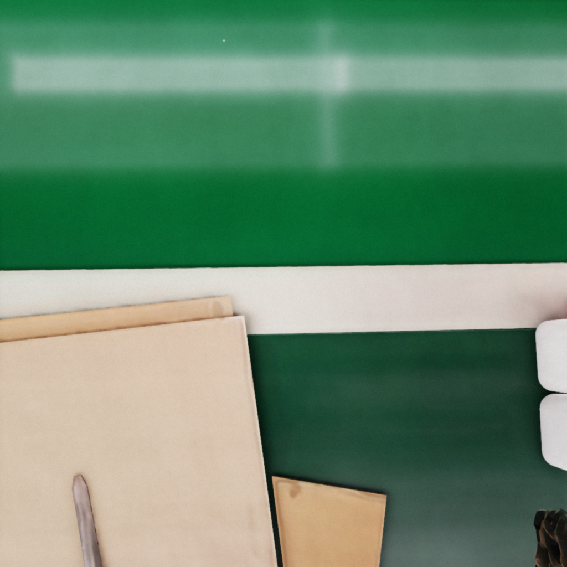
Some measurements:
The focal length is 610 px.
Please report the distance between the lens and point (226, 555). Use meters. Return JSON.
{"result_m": 0.36}
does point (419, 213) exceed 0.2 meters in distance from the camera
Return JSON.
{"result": true}
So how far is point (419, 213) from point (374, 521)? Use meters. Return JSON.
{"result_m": 0.20}
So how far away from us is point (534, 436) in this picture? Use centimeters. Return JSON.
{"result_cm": 38}
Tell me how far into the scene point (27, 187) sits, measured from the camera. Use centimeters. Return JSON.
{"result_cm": 39}
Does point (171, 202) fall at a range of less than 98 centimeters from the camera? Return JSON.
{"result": true}
